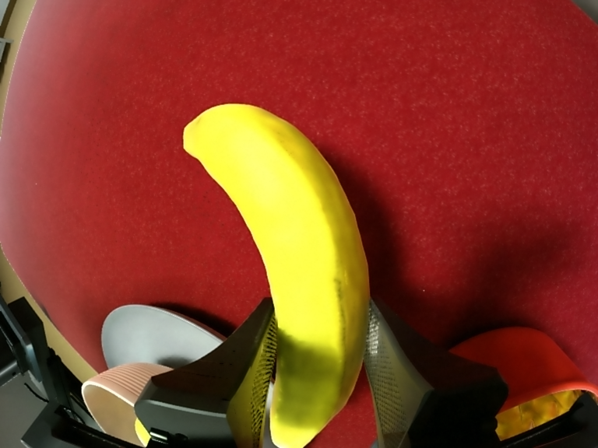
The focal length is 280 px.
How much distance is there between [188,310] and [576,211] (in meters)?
0.293

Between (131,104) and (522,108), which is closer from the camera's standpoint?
(522,108)

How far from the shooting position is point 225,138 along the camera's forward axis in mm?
87

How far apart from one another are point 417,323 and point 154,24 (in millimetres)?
287

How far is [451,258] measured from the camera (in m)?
0.151

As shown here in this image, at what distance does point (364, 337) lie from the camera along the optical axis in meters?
0.102

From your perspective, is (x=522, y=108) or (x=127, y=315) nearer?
(x=522, y=108)

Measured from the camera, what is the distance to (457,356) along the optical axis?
0.202 feet

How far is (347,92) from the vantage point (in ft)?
0.473

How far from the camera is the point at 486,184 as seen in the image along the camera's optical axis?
136 mm

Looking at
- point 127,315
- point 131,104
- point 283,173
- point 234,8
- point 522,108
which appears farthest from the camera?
point 127,315

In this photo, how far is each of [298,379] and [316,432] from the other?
42 millimetres

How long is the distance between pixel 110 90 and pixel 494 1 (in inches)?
11.34

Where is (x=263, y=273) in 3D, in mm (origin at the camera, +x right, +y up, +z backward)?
(-23, -32, -183)

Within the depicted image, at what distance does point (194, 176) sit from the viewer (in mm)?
179

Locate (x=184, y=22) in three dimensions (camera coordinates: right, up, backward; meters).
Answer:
(-0.082, 0.144, -0.155)

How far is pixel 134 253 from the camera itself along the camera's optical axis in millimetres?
212

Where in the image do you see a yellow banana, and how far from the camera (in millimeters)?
(291,215), 83 millimeters
